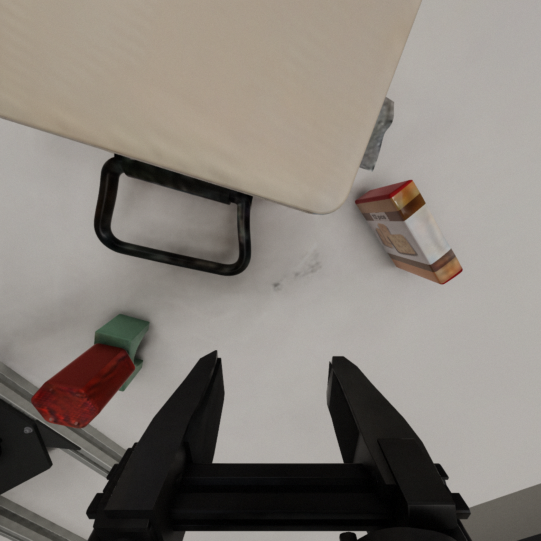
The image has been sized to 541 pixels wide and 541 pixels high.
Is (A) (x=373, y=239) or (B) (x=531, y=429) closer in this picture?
(A) (x=373, y=239)

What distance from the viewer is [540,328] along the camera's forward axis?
0.203 metres

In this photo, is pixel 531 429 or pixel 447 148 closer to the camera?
pixel 447 148

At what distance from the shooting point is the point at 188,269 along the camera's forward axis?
0.176 m

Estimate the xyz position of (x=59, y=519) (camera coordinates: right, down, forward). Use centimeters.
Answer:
(-31.7, 37.5, 28.8)

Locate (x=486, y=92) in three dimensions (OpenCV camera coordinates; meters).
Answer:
(0.159, -0.131, 0.141)

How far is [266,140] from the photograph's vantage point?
0.057 metres

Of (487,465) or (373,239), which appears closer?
(373,239)

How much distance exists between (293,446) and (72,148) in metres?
0.384

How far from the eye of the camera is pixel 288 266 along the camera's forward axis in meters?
0.177

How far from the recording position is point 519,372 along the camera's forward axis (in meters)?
0.220

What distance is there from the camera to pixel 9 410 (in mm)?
191

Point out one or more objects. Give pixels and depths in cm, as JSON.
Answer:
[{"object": "black drawer handle", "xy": [139, 171], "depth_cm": 10.6}, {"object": "red hexagonal block", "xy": [87, 394], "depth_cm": 12.9}, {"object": "green block", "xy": [122, 325], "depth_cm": 17.5}]

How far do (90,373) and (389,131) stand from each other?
0.285 meters

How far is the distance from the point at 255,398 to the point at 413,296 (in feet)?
0.670

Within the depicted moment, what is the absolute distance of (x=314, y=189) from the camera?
2.40 inches

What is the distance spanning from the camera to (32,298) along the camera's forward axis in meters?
0.182

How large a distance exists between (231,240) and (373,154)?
0.441 feet
